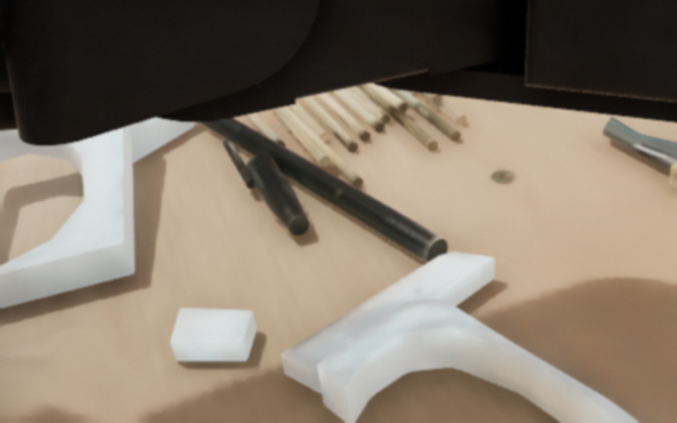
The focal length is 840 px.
Could you check which is nearer to the camera, the black rod at (422, 237) or the craft knife at (614, 131)? Answer: black rod
Tell me whether the wooden stick at (343, 93) is closer to the camera than the small white block at (192, 337). Answer: No
How far is the point at (484, 340) from where the picture was taken? I need it in millimetres. Leave out the unit. Answer: 209
how far is it the point at (427, 114) to the small white block at (192, 337)
I need it in millimetres. Leave out the unit. Answer: 148
how far away is the point at (427, 114) from the camera in this shot
I need it in millimetres. Leave out the unit. Answer: 337
Compare the depth of the point at (82, 216) and the point at (209, 91); which is closer to the camera? Answer: point at (209, 91)
How far back is the point at (236, 144) relative to the point at (413, 85), as seen by the camera? I need it in millimetres. Leave out the unit. Answer: 148
